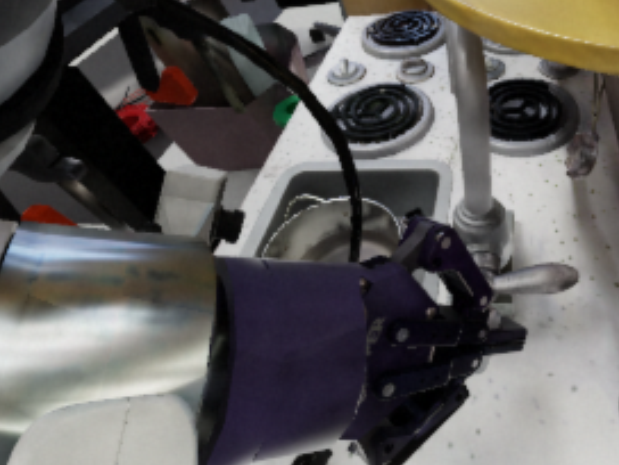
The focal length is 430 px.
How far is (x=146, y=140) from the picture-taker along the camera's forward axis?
1759 mm

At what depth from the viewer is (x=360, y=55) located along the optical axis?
61.0cm

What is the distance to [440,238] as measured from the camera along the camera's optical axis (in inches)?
7.56

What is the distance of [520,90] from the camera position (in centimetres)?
42.4

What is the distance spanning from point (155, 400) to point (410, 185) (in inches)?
14.04

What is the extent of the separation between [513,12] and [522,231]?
0.26 m

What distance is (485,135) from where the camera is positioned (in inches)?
8.82

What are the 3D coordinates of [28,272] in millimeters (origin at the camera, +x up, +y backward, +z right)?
(-7, -140, -59)

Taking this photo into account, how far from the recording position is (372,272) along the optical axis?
0.19 metres

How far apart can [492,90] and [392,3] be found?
0.30 metres

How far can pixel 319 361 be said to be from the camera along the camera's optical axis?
6.35 inches

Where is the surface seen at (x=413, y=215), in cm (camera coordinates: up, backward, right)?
(1.0, -21.9, 5.8)

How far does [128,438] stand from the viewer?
132mm
